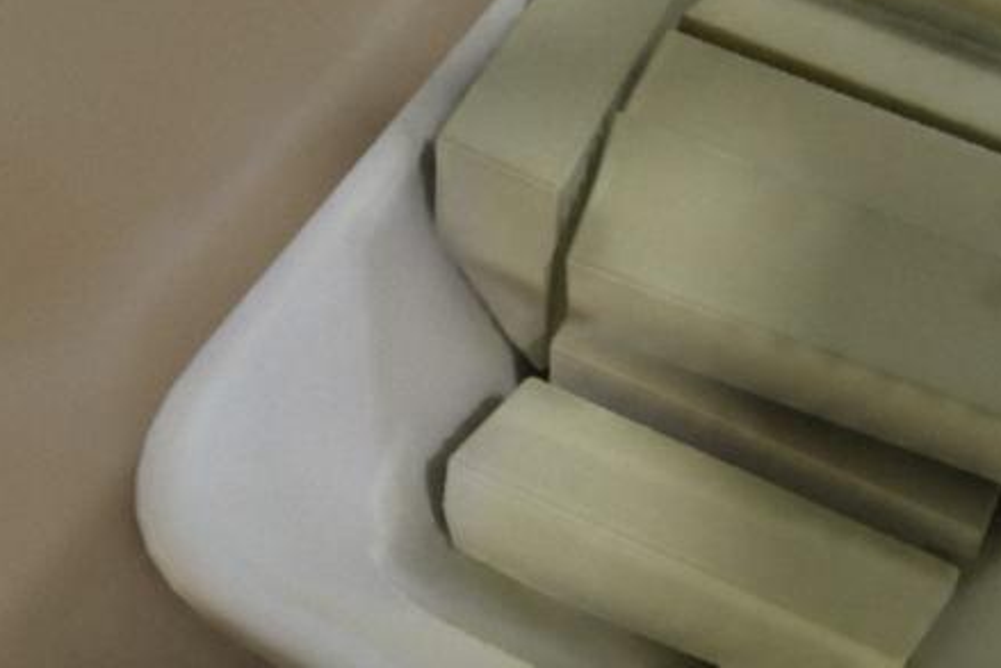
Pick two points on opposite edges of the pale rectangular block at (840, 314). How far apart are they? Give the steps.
Real size ≈ 2.2 cm
Endpoints: (805, 412), (878, 212)
Size in the image = sqrt((878 - 805)^2 + (412 - 212)^2) = 213 px
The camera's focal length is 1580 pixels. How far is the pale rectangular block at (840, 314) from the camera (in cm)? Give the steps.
Distance = focal length * real size / size in the image = 1580 * 2.2 / 213 = 16.3 cm
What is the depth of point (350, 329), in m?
0.172
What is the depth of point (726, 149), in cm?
16.9
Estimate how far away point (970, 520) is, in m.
0.151
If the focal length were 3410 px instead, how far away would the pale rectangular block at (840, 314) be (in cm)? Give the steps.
Distance = focal length * real size / size in the image = 3410 * 2.2 / 213 = 35.2 cm
